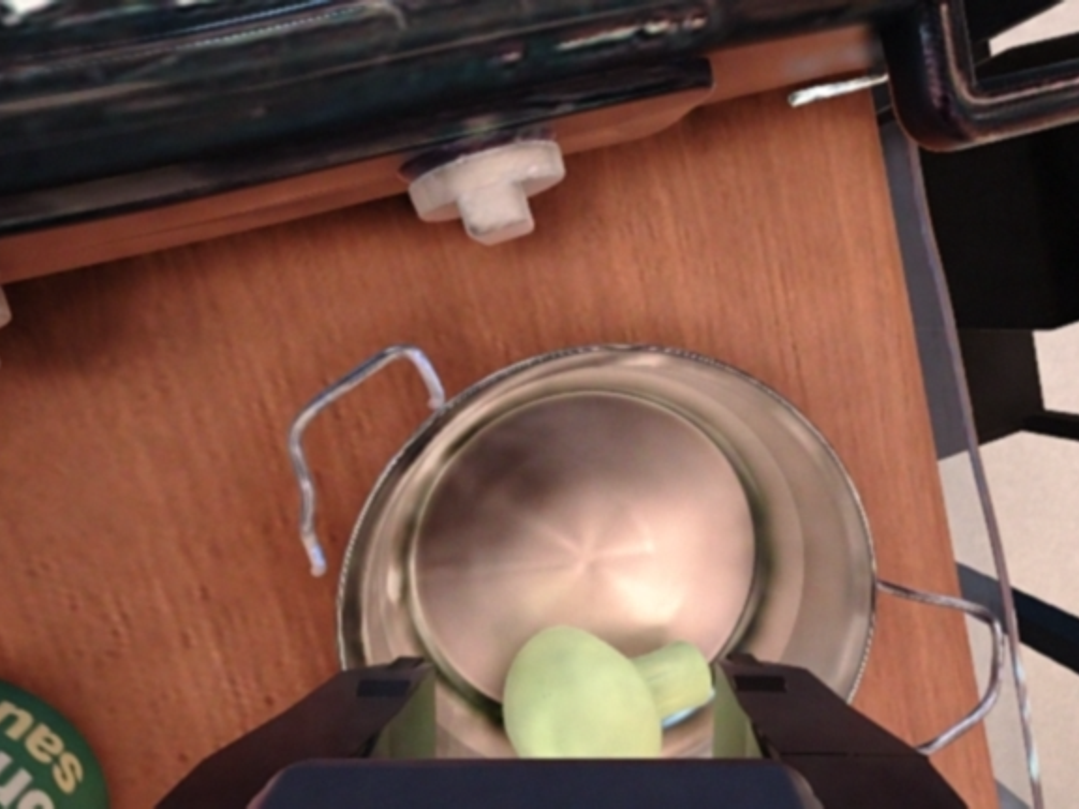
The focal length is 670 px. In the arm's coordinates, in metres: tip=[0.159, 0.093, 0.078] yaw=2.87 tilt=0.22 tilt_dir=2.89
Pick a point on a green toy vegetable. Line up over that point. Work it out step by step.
Green toy vegetable: at (577, 699)
Spot straight below the gripper: (532, 591)
Offset right in the image ~ 0.004 m
Offset up in the image ~ -0.010 m
Image right, in the arm's axes = (cos(yaw), sin(yaw)) = (cos(2.87), sin(2.87)) = (-0.963, 0.268)
Image up, in the arm's axes = (-sin(yaw), cos(yaw)) = (-0.268, -0.963)
Move = offset right * image right + offset up * image up = 0.004 * (-0.963, 0.268) + (-0.010) * (-0.268, -0.963) = (-0.001, 0.011) m
Target = tip + move = (0.159, 0.093) + (-0.001, 0.011) = (0.158, 0.104) m
Distance to move = sqrt((-0.001)**2 + 0.011**2) = 0.011 m
Lined up already (within 0.02 m)? 0.011 < 0.02, so yes
